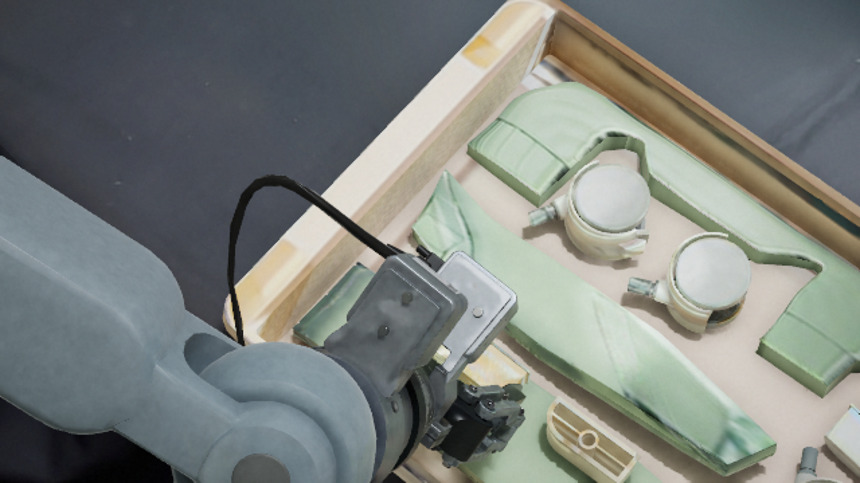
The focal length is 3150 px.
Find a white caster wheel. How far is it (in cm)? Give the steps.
Location: (707, 298)
Endpoints: (667, 308), (745, 256)
Size in pixels = √((745 − 667)² + (308 − 256)²) = 94 px
Actual size ≈ 5.4 cm
Depth = focal length × actual size ÷ size in pixels = 3150 × 5.4 ÷ 94 = 181.0 cm
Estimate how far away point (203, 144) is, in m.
1.838
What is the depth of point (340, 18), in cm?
187.1
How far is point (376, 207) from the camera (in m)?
1.773
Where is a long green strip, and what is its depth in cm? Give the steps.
Location: (599, 332)
Endpoints: (422, 210), (753, 464)
Size in pixels = √((753 − 422)² + (464 − 210)²) = 417 px
Actual size ≈ 23.9 cm
Depth = focal length × actual size ÷ size in pixels = 3150 × 23.9 ÷ 417 = 180.5 cm
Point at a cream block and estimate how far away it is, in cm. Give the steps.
Location: (585, 432)
Endpoints: (547, 415), (628, 476)
Size in pixels = √((628 − 547)² + (476 − 415)²) = 101 px
Actual size ≈ 5.5 cm
Depth = focal length × actual size ÷ size in pixels = 3150 × 5.5 ÷ 101 = 171.5 cm
